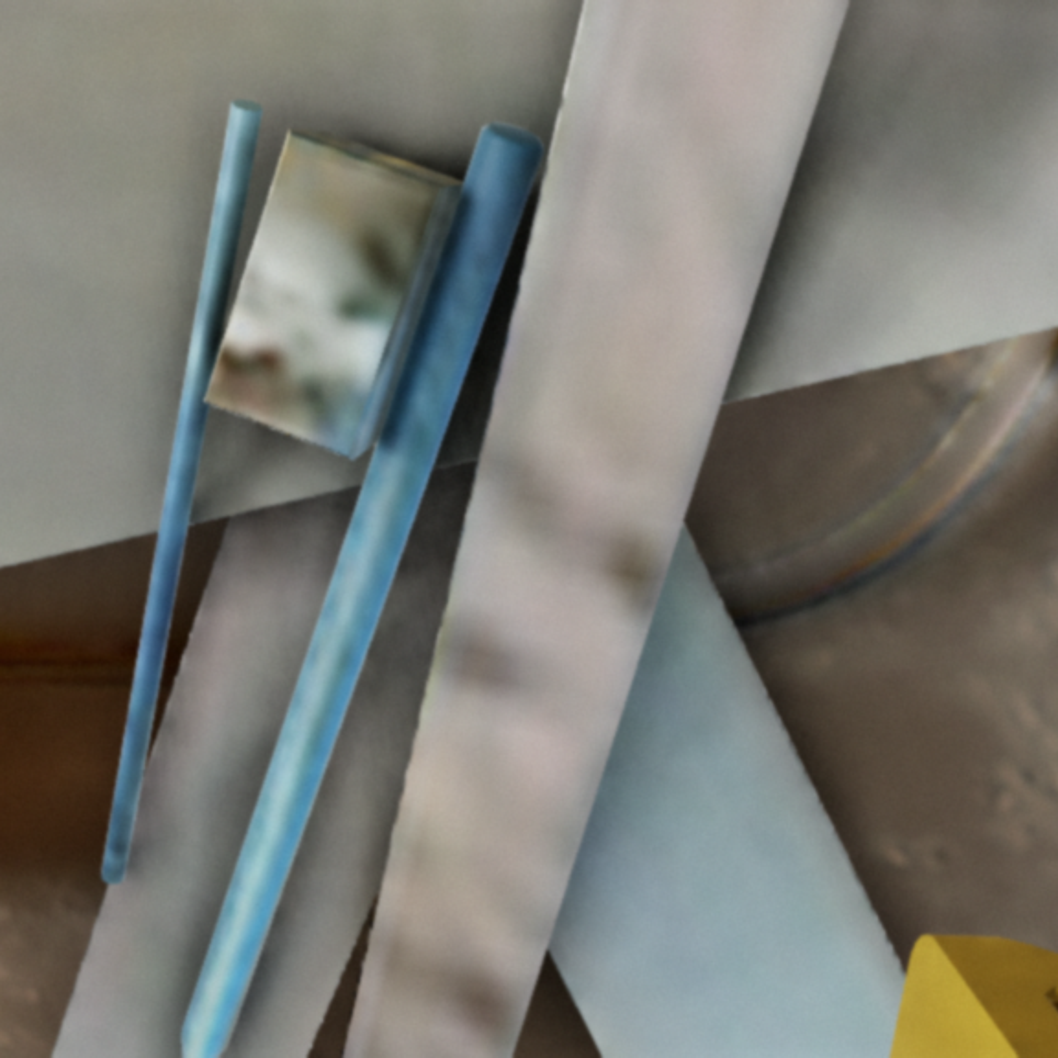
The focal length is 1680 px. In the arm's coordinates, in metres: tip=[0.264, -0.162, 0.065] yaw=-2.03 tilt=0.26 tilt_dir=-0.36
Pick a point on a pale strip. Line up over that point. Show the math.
Pale strip: at (719, 87)
Spot straight below the gripper: (418, 462)
Offset right in the image ≈ 0.032 m
Offset up in the image ≈ 0.045 m
Image right, in the arm's axes = (cos(yaw), sin(yaw)) = (cos(-2.03), sin(-2.03)) = (-0.443, -0.896)
Image up, in the arm's axes = (-sin(yaw), cos(yaw)) = (0.896, -0.443)
Move = offset right · image right + offset up · image up = 0.032 · (-0.443, -0.896) + 0.045 · (0.896, -0.443) = (0.026, -0.049) m
Goal = tip + move = (0.264, -0.162) + (0.026, -0.049) = (0.290, -0.211) m
Distance to move = √(0.026² + (-0.049)²) = 0.055 m
Lined up already (within 0.02 m)? 0.055 ≥ 0.02, so no
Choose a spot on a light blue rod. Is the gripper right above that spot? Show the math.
Light blue rod: at (250, 919)
Spot straight below the gripper: (418, 462)
Offset right in the image ≈ -0.024 m
Offset up in the image ≈ -0.071 m
Image right, in the arm's axes = (cos(yaw), sin(yaw)) = (cos(-2.03), sin(-2.03)) = (-0.443, -0.896)
Image up, in the arm's axes = (-sin(yaw), cos(yaw)) = (0.896, -0.443)
Move = offset right · image right + offset up · image up = -0.024 · (-0.443, -0.896) + (-0.071) · (0.896, -0.443) = (-0.053, 0.053) m
Goal = tip + move = (0.264, -0.162) + (-0.053, 0.053) = (0.211, -0.109) m
Distance to move = √((-0.053)² + 0.053²) = 0.075 m
Lined up (within 0.02 m)? 0.075 ≥ 0.02, so no
